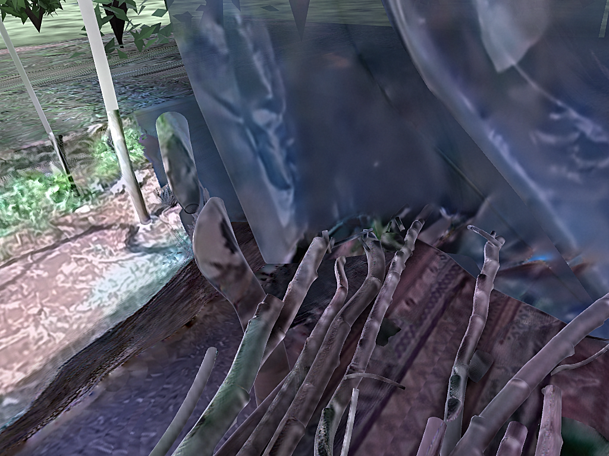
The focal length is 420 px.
Check the photo: how much farther is pixel <282, 344> than the long stem at <284, 447>? No need to be exact. Pixel <282, 344> sits 0.28 m further back.
Which of the jointed stalk at <512, 431> and pixel <76, 452> is at the front, depth-wise? I'd say the jointed stalk at <512, 431>.
Quick one: depth of pixel <312, 272>? No need to be exact. Estimated at 0.49 m.
How much farther away does pixel <115, 401> sit than pixel <363, 355>? No need to be exact. Roughly 1.03 m farther from the camera.
Now find how far the long stem at <284, 447> is from the jointed stalk at <512, 431>. No need to be exact. Close to 0.18 m.
Report the depth value at pixel <356, 309>. No need to be exact. About 0.49 m.
what depth is pixel <452, 455> at
No need to be exact. The depth is 0.33 m.
